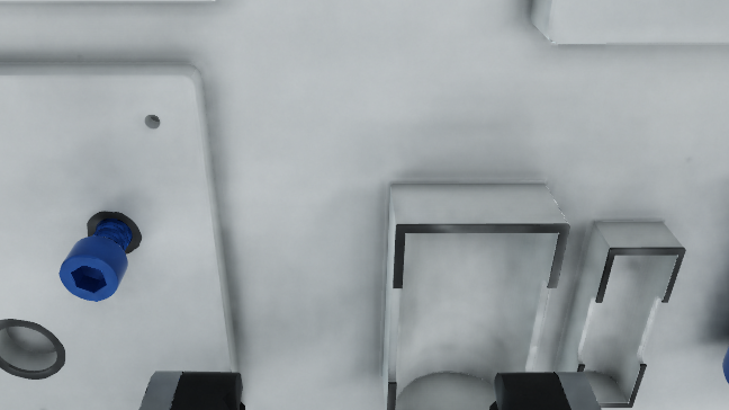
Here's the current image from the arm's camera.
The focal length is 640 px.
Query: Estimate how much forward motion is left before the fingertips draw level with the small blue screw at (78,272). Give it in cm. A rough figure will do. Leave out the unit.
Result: 3
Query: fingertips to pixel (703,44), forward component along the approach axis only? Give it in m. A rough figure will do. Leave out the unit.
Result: 0.06
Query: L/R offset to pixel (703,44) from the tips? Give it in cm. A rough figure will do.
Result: 7 to the right
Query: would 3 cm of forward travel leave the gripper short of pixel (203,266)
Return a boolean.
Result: True
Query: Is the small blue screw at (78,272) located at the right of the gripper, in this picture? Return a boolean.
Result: False
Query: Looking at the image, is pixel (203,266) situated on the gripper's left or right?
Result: left
